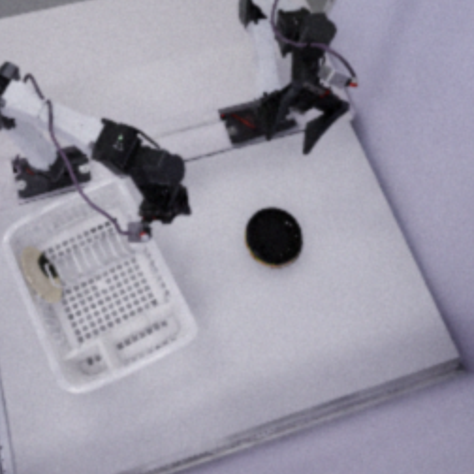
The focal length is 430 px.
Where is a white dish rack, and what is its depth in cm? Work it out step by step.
Pixel: (79, 373)
Edge pixels: (51, 203), (135, 370)
Size in pixels = √((135 - 51)² + (370 - 203)²) = 187 px
Real size ≈ 42.8 cm
Depth = focal length × real size / size in pixels = 430 × 42.8 / 187 = 98.4 cm
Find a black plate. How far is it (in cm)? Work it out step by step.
Pixel: (281, 236)
Edge pixels: (274, 206), (274, 265)
Size in pixels = 265 - 206 = 59 px
Real size ≈ 15.4 cm
Depth = focal length × real size / size in pixels = 430 × 15.4 / 59 = 112.2 cm
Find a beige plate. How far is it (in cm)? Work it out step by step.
Pixel: (29, 254)
Edge pixels: (24, 249), (58, 300)
Size in pixels = √((58 - 24)² + (300 - 249)²) = 61 px
Real size ≈ 14.7 cm
Depth = focal length × real size / size in pixels = 430 × 14.7 / 61 = 103.6 cm
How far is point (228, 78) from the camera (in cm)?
130.3
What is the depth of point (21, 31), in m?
1.322
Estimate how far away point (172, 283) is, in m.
0.977
